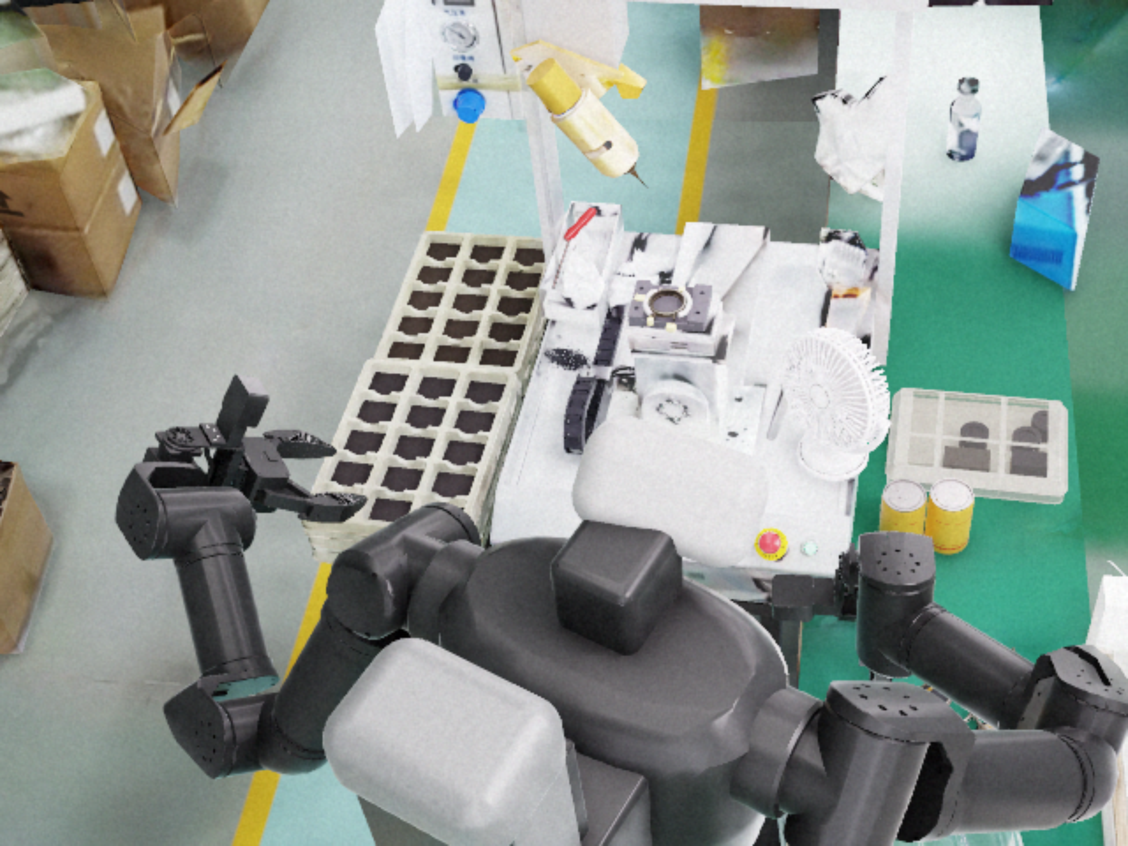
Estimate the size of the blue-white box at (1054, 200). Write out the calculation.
Physical size ≈ 21.7 cm
Edge pixels: (1040, 273), (1067, 139)
Apparent size = sqrt((1067 - 1040)^2 + (273 - 139)^2) = 137 px
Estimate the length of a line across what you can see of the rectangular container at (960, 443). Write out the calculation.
Physical size ≈ 23.3 cm
Edge pixels: (888, 437), (1067, 453)
Apparent size = sqrt((1067 - 888)^2 + (453 - 437)^2) = 180 px
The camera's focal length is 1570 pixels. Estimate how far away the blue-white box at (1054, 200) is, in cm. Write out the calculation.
Distance from the camera = focal length * physical size / apparent size = 1570 * 21.7 / 137 = 248.7 cm
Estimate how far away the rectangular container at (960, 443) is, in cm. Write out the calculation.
Distance from the camera = focal length * physical size / apparent size = 1570 * 23.3 / 180 = 203.2 cm
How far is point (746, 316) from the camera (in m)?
2.160
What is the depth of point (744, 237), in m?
2.272
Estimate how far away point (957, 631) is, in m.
1.572
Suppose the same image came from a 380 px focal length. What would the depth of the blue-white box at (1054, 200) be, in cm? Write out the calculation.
Distance from the camera = focal length * physical size / apparent size = 380 * 21.7 / 137 = 60.2 cm
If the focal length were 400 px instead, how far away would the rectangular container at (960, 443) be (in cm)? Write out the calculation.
Distance from the camera = focal length * physical size / apparent size = 400 * 23.3 / 180 = 51.8 cm
